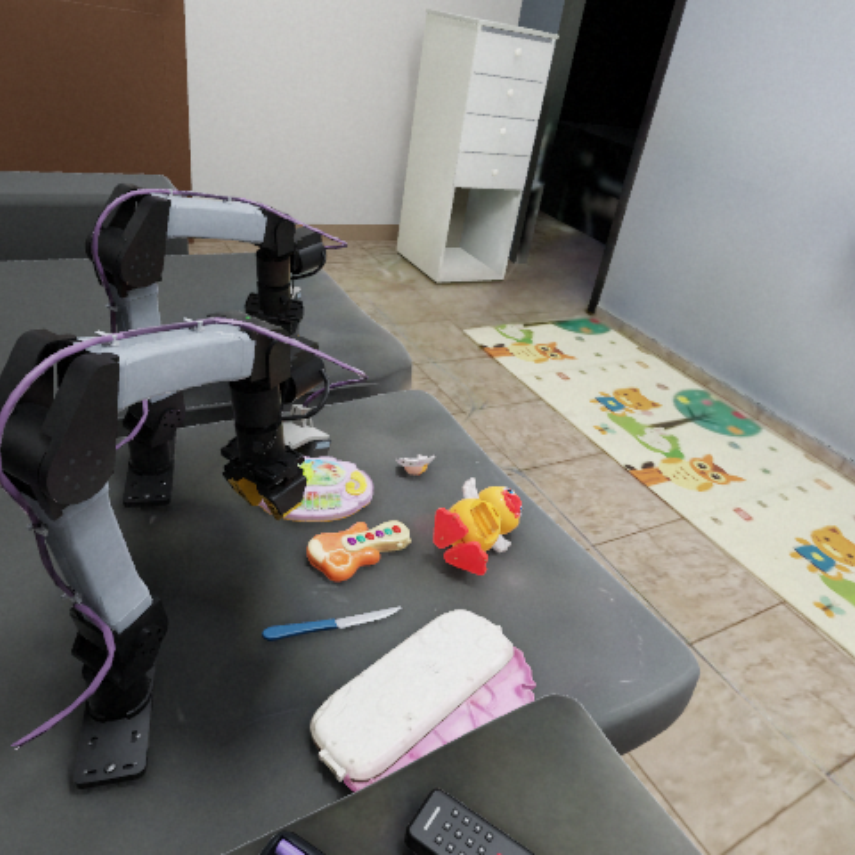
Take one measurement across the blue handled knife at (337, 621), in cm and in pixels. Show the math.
True size ≈ 19.0 cm
Endpoints: (262, 635), (398, 610)
Apparent size = √((398 − 262)² + (635 − 610)²) = 138 px
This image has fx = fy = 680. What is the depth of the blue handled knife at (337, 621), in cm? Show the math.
Depth = focal length × true size ÷ apparent size = 680 × 19.0 ÷ 138 = 93.6 cm
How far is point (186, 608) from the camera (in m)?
0.930
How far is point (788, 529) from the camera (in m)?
2.063
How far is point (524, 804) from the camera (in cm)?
60.9
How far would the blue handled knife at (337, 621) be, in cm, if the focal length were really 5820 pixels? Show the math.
Depth = focal length × true size ÷ apparent size = 5820 × 19.0 ÷ 138 = 801.3 cm
